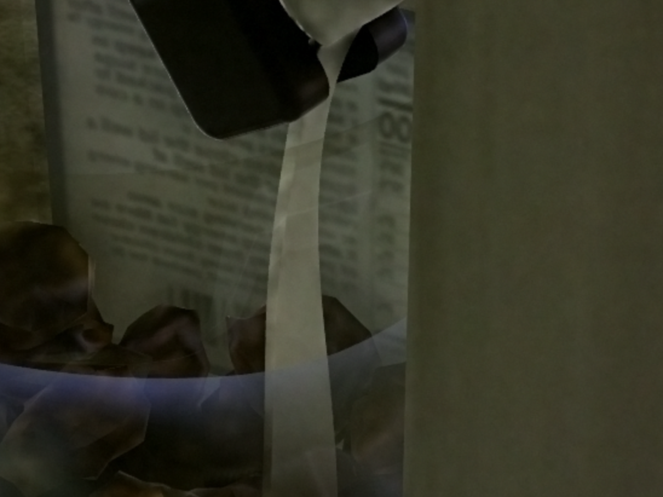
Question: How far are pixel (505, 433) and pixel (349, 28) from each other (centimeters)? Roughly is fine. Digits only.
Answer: 14

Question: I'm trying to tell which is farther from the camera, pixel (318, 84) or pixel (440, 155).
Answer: pixel (318, 84)

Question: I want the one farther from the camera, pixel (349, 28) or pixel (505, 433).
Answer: pixel (349, 28)

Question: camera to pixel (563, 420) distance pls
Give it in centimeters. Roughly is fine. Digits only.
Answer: 20

